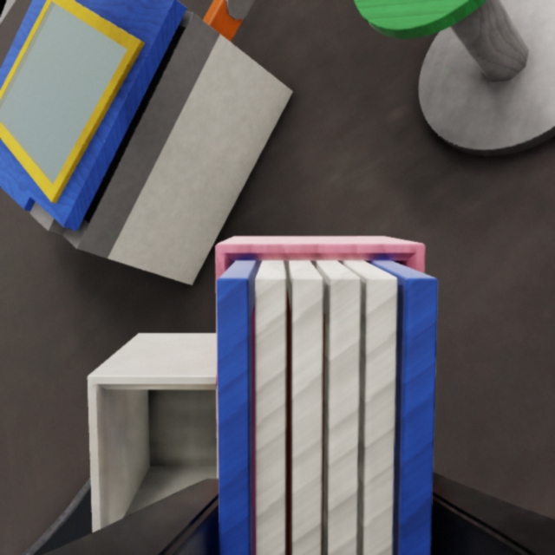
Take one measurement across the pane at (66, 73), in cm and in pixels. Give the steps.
Actual size ≈ 10.5 cm
Opposite edges: (18, 161), (99, 15)
Apparent size = √((99 − 18)² + (161 − 15)²) = 167 px
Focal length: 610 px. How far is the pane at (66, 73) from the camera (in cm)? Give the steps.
Depth = focal length × actual size ÷ apparent size = 610 × 10.5 ÷ 167 = 38.4 cm
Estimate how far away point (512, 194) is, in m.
0.300
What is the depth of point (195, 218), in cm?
40.3
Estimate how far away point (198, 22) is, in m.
0.344
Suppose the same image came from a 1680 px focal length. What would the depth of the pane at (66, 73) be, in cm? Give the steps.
Depth = focal length × actual size ÷ apparent size = 1680 × 10.5 ÷ 167 = 105.6 cm
